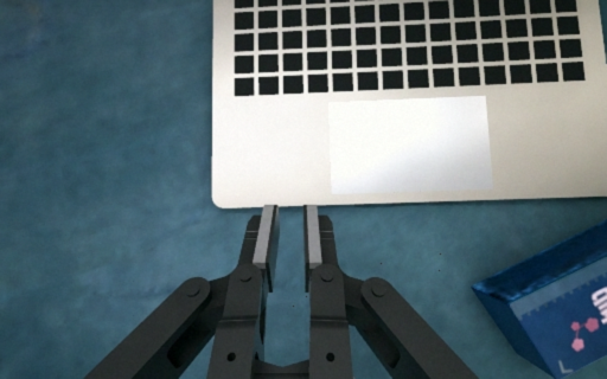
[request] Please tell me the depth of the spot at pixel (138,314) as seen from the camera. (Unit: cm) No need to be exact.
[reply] 22
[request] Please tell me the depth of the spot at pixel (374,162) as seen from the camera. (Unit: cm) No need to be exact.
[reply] 22
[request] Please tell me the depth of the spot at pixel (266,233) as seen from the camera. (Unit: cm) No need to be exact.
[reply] 13
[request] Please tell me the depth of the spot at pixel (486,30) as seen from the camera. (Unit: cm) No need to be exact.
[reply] 22
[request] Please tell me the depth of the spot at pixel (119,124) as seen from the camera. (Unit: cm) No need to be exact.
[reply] 24
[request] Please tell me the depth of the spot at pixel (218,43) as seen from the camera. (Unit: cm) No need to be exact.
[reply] 23
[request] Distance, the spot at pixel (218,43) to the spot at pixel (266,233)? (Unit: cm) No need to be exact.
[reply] 18
